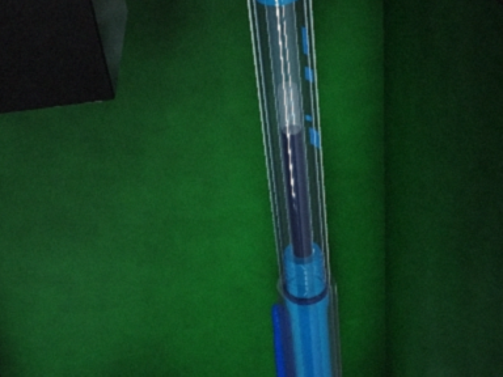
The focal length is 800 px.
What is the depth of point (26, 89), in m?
0.084
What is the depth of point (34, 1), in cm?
7.8
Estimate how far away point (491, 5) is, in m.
0.103
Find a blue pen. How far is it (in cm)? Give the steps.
Position in the image: (286, 76)
Edge pixels: (263, 131), (319, 127)
Size in pixels = sqrt((319 - 263)^2 + (131 - 127)^2) = 56 px
Actual size: about 1.0 cm
Distance from the camera = focal length * actual size / size in pixels = 800 * 1.0 / 56 = 14.3 cm
